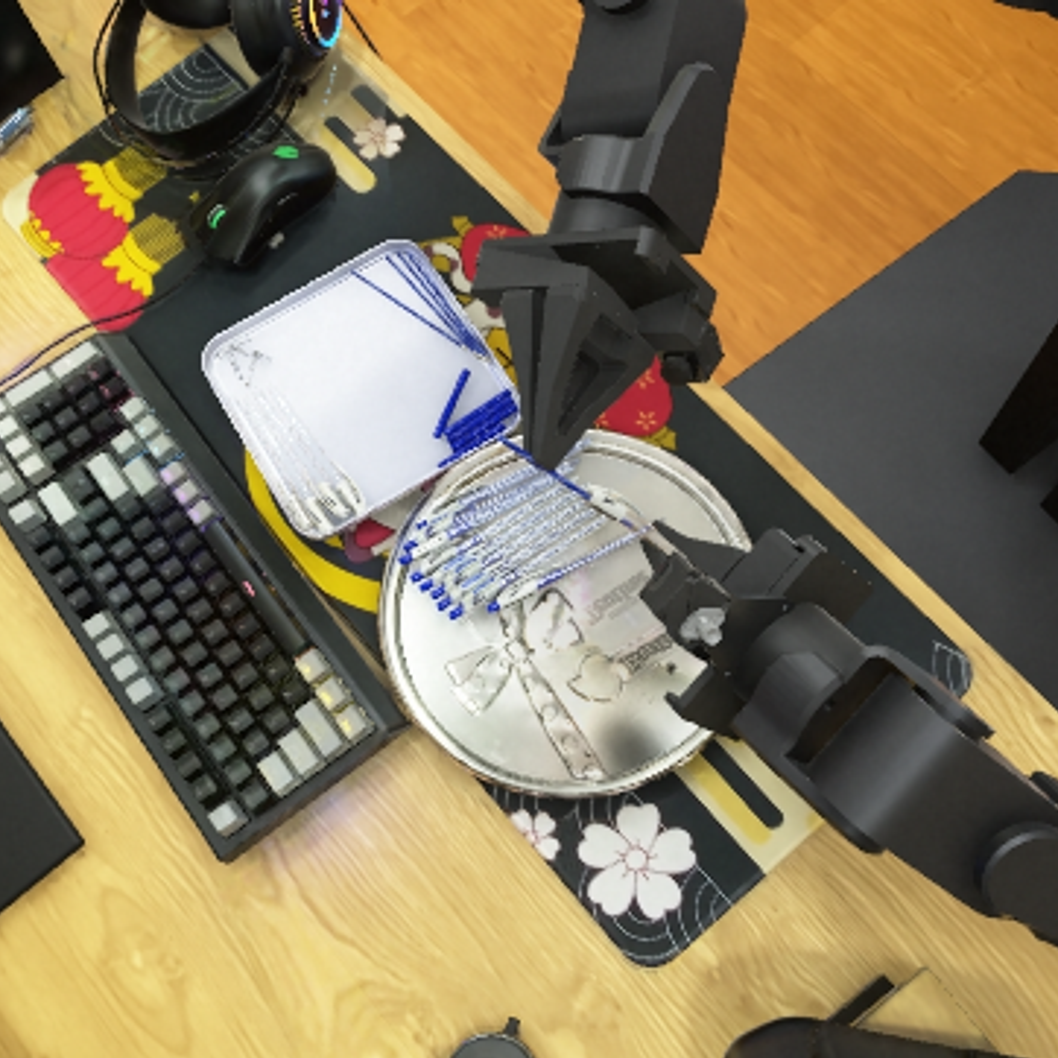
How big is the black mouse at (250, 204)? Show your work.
Physical size ≈ 11.7 cm
Edge pixels: (201, 244), (321, 148)
Size in the image = √((321 − 201)² + (244 − 148)²) = 154 px
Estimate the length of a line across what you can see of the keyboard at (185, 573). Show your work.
Physical size ≈ 14.9 cm
Edge pixels: (82, 649), (259, 519)
Size in the image = √((259 − 82)² + (649 − 519)²) = 220 px
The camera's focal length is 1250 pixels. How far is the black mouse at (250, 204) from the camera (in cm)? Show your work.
Distance = focal length × physical size ÷ size in the image = 1250 × 11.7 ÷ 154 = 95.0 cm
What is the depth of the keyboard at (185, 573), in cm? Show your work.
Distance = focal length × physical size ÷ size in the image = 1250 × 14.9 ÷ 220 = 84.7 cm
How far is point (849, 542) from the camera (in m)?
0.84
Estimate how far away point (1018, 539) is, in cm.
134.6
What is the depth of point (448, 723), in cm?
82.7
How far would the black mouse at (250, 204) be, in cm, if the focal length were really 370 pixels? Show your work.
Distance = focal length × physical size ÷ size in the image = 370 × 11.7 ÷ 154 = 28.1 cm
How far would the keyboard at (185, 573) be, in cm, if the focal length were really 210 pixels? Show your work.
Distance = focal length × physical size ÷ size in the image = 210 × 14.9 ÷ 220 = 14.2 cm
